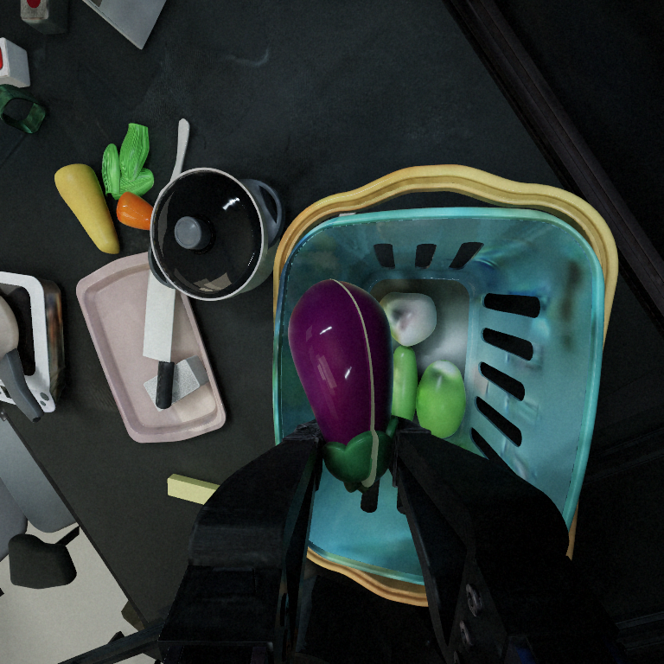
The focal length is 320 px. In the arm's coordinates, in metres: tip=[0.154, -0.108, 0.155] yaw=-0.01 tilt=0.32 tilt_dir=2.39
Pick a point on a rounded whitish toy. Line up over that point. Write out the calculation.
Rounded whitish toy: at (405, 327)
Going straight down, the gripper lands at: (382, 344)
Error right in the image ≈ 0.022 m
Error up in the image ≈ 0.020 m
Image right, in the arm's axes = (cos(yaw), sin(yaw)) = (cos(-0.01), sin(-0.01)) = (1.000, -0.010)
Image up, in the arm's axes = (-sin(yaw), cos(yaw)) = (0.010, 1.000)
Move = error right × image right + error up × image up = 0.022 × (1.000, -0.010) + 0.020 × (0.010, 1.000) = (0.022, 0.020) m
Goal = tip + move = (0.154, -0.108) + (0.022, 0.020) = (0.176, -0.088) m
Length of the move = √(0.022² + 0.020²) = 0.030 m
Lined up before moving (within 0.02 m)? 0.030 ≥ 0.02, so no
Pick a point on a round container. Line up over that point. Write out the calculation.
Round container: at (273, 232)
Going straight down, the gripper lands at: (382, 344)
Error right in the image ≈ -0.095 m
Error up in the image ≈ 0.101 m
Image right, in the arm's axes = (cos(yaw), sin(yaw)) = (cos(-0.01), sin(-0.01)) = (1.000, -0.010)
Image up, in the arm's axes = (-sin(yaw), cos(yaw)) = (0.010, 1.000)
Move = error right × image right + error up × image up = -0.095 × (1.000, -0.010) + 0.101 × (0.010, 1.000) = (-0.094, 0.102) m
Goal = tip + move = (0.154, -0.108) + (-0.094, 0.102) = (0.060, -0.006) m
Length of the move = √((-0.094)² + 0.102²) = 0.139 m
Lined up before moving (within 0.02 m)? 0.139 ≥ 0.02, so no
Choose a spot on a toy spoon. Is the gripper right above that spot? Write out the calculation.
Toy spoon: at (182, 141)
Going straight down, the gripper lands at: (382, 344)
Error right in the image ≈ -0.211 m
Error up in the image ≈ 0.201 m
Image right, in the arm's axes = (cos(yaw), sin(yaw)) = (cos(-0.01), sin(-0.01)) = (1.000, -0.010)
Image up, in the arm's axes = (-sin(yaw), cos(yaw)) = (0.010, 1.000)
Move = error right × image right + error up × image up = -0.211 × (1.000, -0.010) + 0.201 × (0.010, 1.000) = (-0.209, 0.203) m
Goal = tip + move = (0.154, -0.108) + (-0.209, 0.203) = (-0.055, 0.095) m
Length of the move = √((-0.209)² + 0.203²) = 0.291 m
Lined up (within 0.02 m)? 0.291 ≥ 0.02, so no
